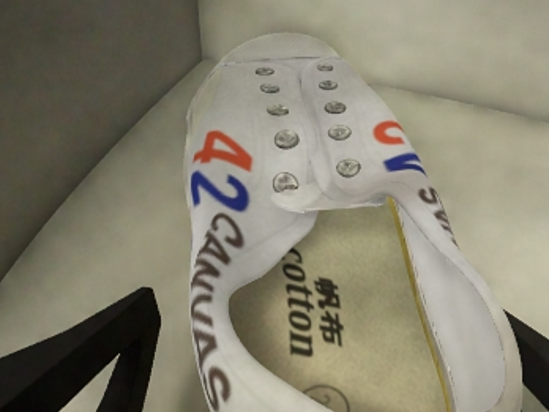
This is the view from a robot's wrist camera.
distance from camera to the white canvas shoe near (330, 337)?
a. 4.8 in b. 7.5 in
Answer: a
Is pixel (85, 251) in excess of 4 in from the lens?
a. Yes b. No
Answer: a
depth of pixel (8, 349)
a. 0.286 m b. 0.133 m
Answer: b
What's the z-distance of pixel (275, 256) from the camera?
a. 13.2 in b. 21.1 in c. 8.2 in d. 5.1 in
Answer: d
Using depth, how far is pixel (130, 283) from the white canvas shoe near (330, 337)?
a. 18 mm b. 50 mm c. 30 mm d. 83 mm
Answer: d
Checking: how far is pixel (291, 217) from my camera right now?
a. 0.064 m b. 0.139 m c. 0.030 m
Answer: b
